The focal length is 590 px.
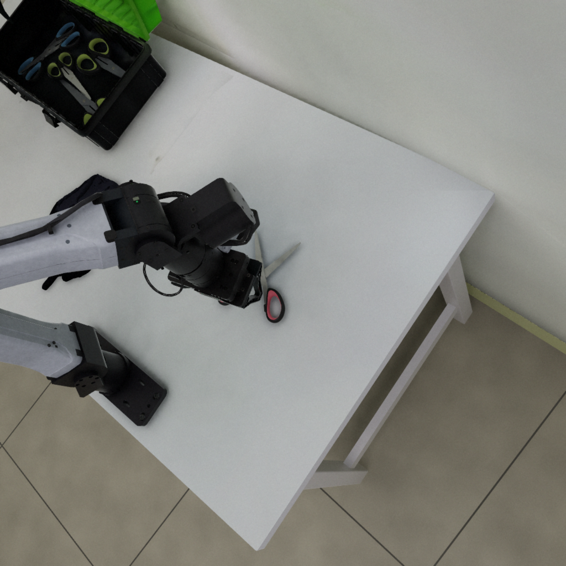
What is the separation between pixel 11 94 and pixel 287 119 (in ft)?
2.136

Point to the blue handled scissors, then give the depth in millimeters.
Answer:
[41,66], 1221 millimeters

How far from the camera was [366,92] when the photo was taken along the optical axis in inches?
32.03

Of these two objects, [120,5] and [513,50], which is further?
[120,5]

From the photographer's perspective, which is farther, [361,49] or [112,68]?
[112,68]

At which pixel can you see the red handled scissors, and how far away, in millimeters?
[269,292], 893 millimeters

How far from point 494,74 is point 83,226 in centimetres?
43.3

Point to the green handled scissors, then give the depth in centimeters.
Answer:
(114, 69), 114.6 centimeters

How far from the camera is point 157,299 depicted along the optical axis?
97.2 cm

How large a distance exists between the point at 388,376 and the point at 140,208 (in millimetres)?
1049

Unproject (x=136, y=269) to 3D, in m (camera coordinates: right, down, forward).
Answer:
(-0.251, -0.023, 1.005)

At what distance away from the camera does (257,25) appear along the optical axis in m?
0.860

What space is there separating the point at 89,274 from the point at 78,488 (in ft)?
3.220

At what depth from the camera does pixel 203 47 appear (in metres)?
1.145

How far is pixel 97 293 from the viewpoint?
1.019 m

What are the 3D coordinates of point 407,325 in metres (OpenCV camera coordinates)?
(0.174, 0.060, 0.820)

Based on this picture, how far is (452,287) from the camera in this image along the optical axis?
1188 millimetres

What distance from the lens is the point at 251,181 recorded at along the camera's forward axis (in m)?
0.974

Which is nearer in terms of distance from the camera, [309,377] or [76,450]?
[309,377]

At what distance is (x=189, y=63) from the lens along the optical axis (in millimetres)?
1096
